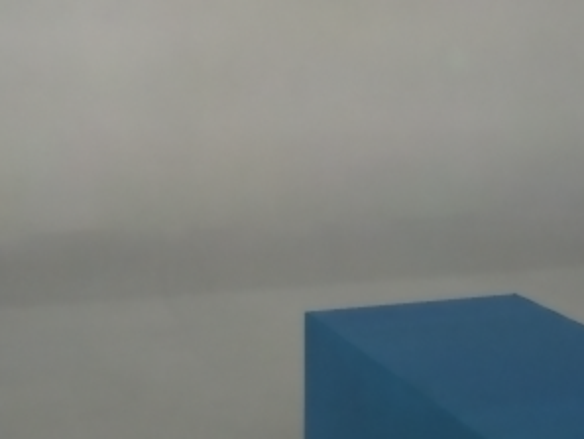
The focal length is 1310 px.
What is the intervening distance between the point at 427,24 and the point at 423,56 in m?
0.011

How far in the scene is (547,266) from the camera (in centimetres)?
44.0

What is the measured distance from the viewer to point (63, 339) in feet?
1.145

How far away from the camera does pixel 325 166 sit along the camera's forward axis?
43.4 cm

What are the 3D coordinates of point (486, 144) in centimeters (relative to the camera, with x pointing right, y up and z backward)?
(6.7, 2.6, -45.2)

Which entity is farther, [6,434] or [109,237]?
[109,237]

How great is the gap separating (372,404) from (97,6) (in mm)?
237

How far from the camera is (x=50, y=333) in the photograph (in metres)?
0.355

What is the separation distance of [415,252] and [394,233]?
10 millimetres

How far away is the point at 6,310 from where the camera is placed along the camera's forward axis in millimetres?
379

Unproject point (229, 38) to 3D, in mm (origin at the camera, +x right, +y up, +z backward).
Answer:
(-20, 58, -416)

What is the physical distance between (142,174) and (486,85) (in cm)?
12.3

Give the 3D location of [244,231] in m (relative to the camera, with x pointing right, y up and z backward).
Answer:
(-0.015, -0.004, -0.426)

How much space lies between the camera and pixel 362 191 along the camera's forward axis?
0.440m

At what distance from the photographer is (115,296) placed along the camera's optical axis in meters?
0.394

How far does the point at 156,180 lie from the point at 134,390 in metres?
0.122

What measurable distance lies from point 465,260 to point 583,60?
0.278ft

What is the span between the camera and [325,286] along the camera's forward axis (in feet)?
1.349

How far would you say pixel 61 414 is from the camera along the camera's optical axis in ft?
0.952
